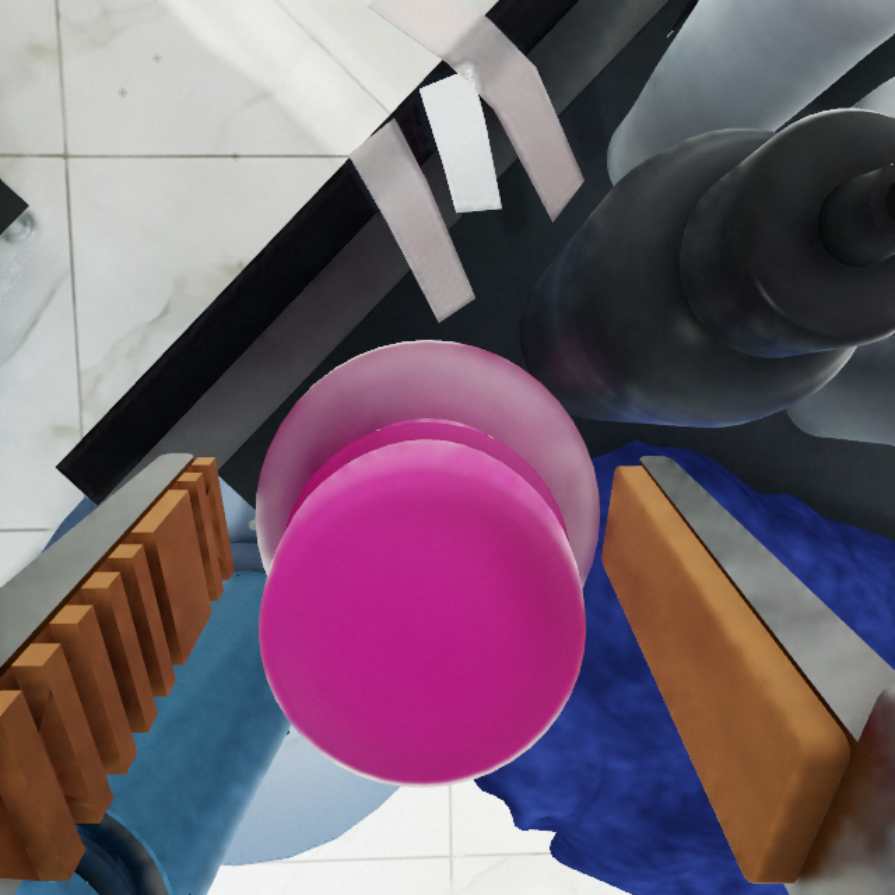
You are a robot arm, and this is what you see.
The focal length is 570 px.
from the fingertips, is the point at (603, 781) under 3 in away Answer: nope
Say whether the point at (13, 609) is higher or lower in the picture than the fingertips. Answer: lower
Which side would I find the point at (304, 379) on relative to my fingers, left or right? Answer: left
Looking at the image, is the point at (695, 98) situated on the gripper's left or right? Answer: right
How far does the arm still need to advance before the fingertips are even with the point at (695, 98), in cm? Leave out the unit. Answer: 9.3
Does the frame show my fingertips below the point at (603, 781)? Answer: nope
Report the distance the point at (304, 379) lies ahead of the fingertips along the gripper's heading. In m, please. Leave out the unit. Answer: 0.127
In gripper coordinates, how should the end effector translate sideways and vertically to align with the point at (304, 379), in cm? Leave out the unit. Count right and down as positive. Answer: [-4.3, 2.2]
